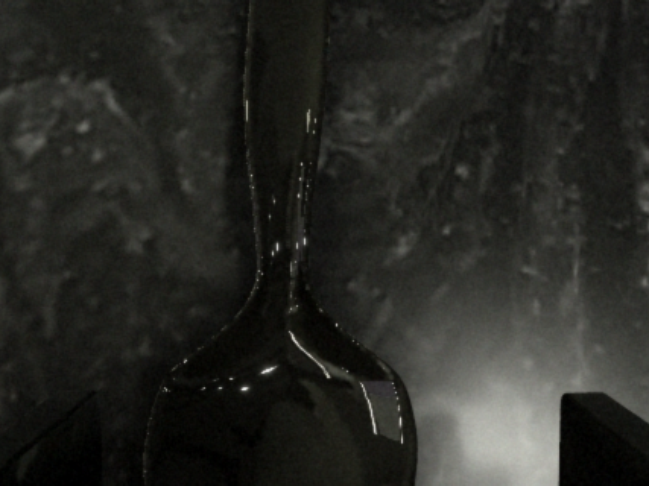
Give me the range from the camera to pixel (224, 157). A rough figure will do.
18 cm
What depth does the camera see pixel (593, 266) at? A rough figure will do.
18 cm
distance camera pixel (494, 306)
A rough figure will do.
17 cm
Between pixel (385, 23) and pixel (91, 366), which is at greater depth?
Pixel (385, 23)
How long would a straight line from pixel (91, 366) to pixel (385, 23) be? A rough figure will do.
12 cm
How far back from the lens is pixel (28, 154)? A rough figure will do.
18 cm
